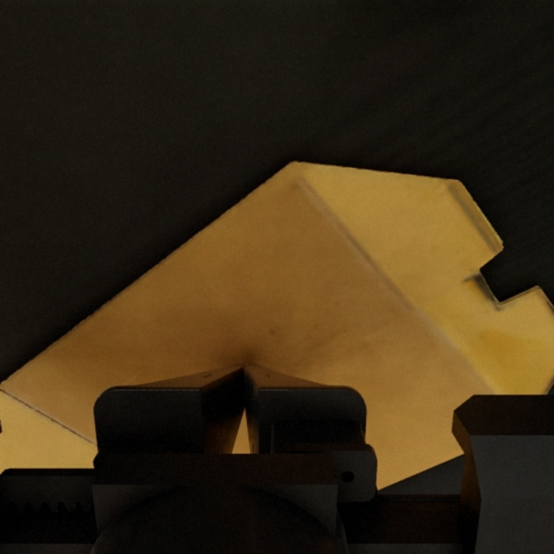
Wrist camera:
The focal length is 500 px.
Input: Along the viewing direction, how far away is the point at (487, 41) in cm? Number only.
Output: 13.8
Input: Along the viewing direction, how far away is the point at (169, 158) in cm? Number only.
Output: 15.7
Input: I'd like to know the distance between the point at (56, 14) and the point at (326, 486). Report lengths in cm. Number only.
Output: 13.5
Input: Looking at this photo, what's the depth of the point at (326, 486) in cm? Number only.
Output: 9.8
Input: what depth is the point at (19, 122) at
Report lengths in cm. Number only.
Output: 15.0
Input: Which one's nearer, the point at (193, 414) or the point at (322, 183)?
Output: point at (193, 414)
